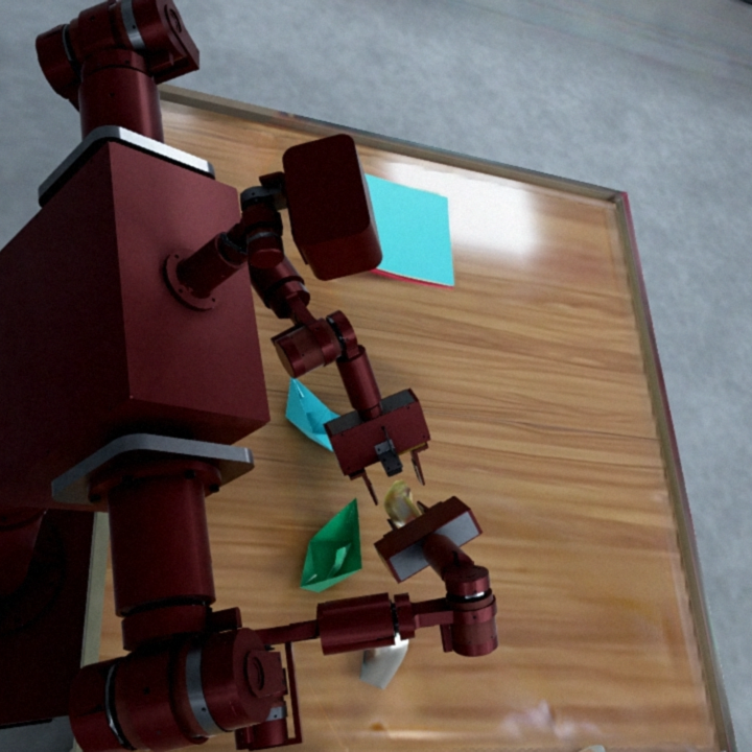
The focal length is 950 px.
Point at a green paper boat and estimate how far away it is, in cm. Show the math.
Position in the image: (342, 561)
Opposite edges: (328, 586), (346, 505)
Apparent span = √((346 − 328)² + (586 − 505)²) = 83 px
True span ≈ 13.5 cm
Distance from the camera = focal length × true span ÷ apparent span = 950 × 13.5 ÷ 83 = 154.5 cm
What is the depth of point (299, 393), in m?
1.632
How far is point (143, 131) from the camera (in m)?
1.074
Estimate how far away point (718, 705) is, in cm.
170.9
